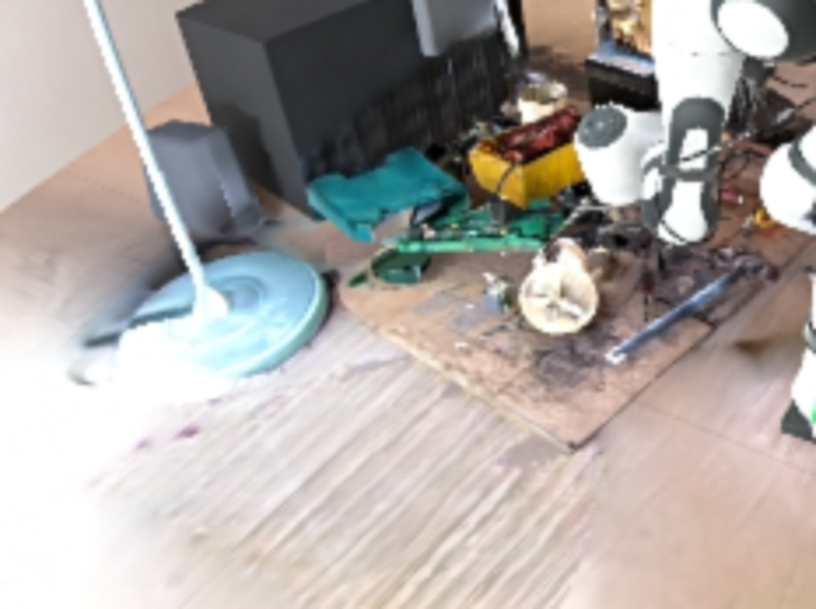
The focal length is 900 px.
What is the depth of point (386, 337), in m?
1.478
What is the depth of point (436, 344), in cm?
144.2
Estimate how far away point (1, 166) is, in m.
2.112
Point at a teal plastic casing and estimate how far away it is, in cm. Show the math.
Position in the image: (372, 190)
Edges: (325, 217), (449, 175)
Size in the image = sqrt((449 - 325)^2 + (217 - 175)^2) = 131 px
Physical size ≈ 24.7 cm
Depth = focal length * physical size / size in the image = 900 * 24.7 / 131 = 169.7 cm
